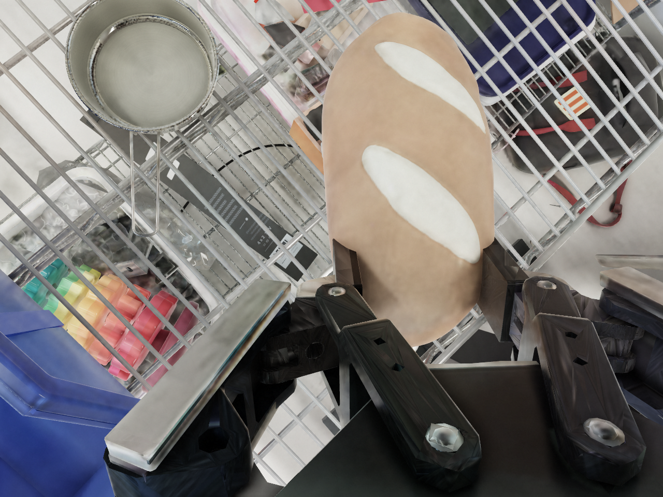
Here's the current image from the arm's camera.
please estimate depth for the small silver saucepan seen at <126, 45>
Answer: I'd say 33.6 cm.
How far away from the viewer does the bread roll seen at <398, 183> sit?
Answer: Close to 14.8 cm.
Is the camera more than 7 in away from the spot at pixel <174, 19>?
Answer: Yes
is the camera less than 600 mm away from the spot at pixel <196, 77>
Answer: Yes
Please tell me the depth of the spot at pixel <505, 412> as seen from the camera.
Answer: About 8.6 cm.
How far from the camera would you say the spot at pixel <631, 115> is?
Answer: I'd say 106.5 cm.
